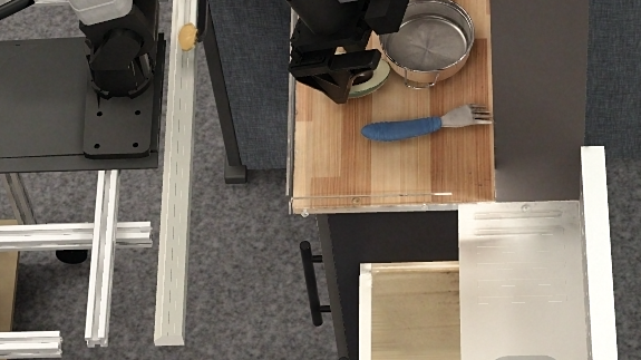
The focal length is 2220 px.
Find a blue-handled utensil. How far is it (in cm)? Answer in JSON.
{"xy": [416, 128], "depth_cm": 226.8}
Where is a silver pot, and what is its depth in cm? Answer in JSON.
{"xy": [442, 27], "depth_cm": 234.4}
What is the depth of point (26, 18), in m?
3.158
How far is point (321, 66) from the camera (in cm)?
219.9
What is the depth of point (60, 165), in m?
2.284
